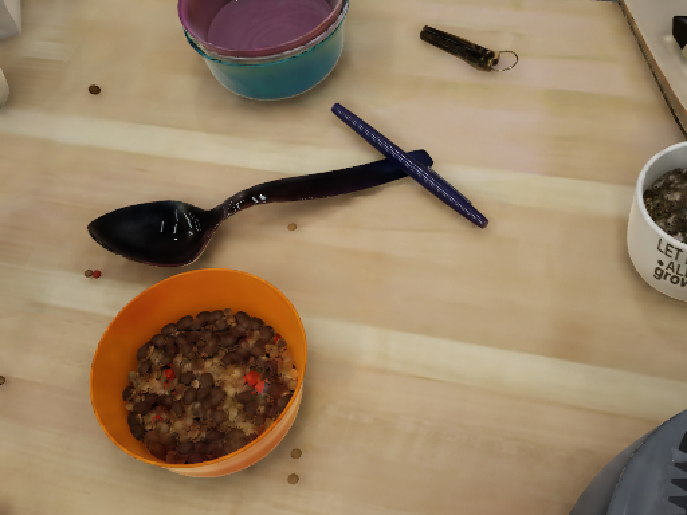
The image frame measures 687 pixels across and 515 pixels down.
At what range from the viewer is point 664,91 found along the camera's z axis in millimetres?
583

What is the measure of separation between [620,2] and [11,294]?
1.570 ft

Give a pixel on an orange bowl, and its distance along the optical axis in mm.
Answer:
(252, 294), 500 mm

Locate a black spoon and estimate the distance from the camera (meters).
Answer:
(163, 240), 0.570 meters

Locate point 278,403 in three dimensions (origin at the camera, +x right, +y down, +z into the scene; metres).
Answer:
(-0.036, 0.082, 0.485)

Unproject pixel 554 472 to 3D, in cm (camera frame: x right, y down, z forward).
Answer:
(11.1, 11.3, 45.5)

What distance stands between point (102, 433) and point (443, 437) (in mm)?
197

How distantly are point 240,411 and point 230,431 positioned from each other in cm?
1.5

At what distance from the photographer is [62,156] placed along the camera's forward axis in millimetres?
633

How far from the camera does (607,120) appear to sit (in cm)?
58.5

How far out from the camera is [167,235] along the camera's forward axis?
57.3 cm

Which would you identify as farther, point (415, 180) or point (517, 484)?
point (415, 180)

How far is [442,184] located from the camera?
55.7cm

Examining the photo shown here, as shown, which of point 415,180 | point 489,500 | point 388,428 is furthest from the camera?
point 415,180

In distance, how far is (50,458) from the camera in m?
0.498

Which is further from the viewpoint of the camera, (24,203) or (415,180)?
(24,203)

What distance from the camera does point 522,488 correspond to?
45.3cm

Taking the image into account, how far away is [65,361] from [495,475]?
268mm

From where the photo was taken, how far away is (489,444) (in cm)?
46.9
